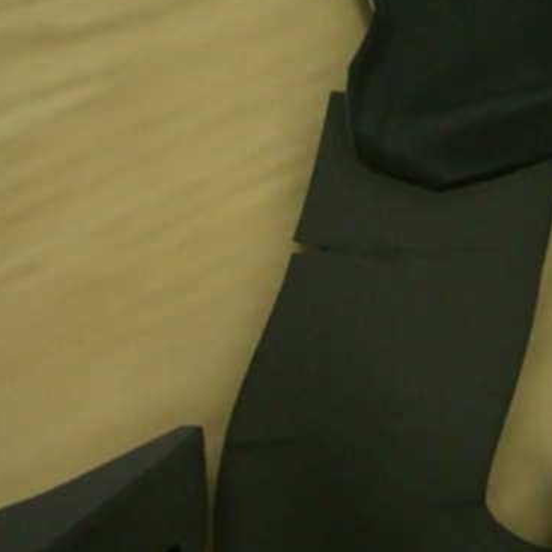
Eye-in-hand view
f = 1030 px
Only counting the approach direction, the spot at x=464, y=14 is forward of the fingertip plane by 5.8 centimetres.
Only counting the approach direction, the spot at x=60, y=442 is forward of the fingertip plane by 2.1 centimetres.
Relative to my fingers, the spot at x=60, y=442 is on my left.
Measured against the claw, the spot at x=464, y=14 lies right.
